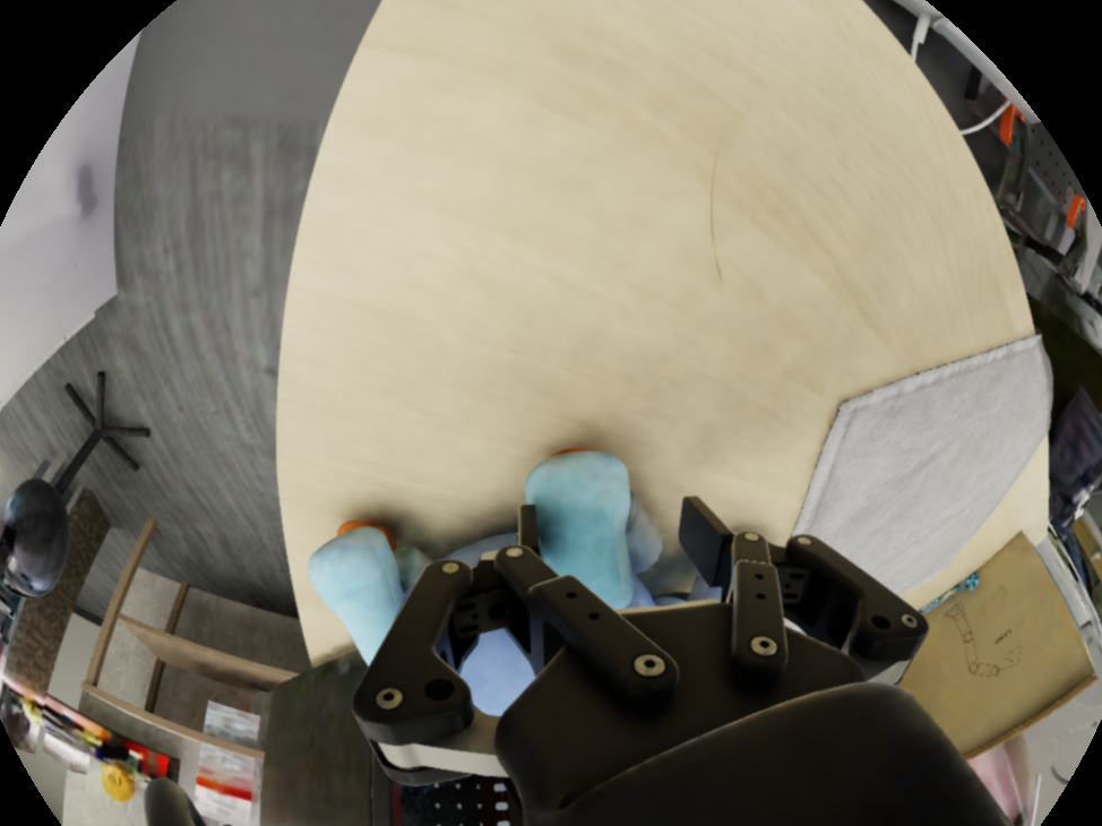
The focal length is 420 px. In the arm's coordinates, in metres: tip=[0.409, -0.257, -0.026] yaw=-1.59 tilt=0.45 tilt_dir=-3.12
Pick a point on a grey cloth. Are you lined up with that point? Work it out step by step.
Grey cloth: pixel (892, 497)
Where the gripper would land: (600, 482)
Offset right in the picture ≈ 0.238 m
Offset up in the picture ≈ -0.042 m
Picture right, in the arm's axes = (cos(yaw), sin(yaw)) = (cos(-1.59), sin(-1.59)) = (-0.019, -1.000)
Picture up, in the arm's axes = (-sin(yaw), cos(yaw)) = (1.000, -0.019)
Move = offset right * picture right + offset up * picture up = 0.238 * (-0.019, -1.000) + (-0.042) * (1.000, -0.019) = (-0.047, -0.237) m
Target = tip + move = (0.409, -0.257) + (-0.047, -0.237) = (0.362, -0.494) m
Length of the move = sqrt((-0.047)^2 + (-0.237)^2) = 0.242 m
Lined up (within 0.02 m)? 0.242 >= 0.02, so no
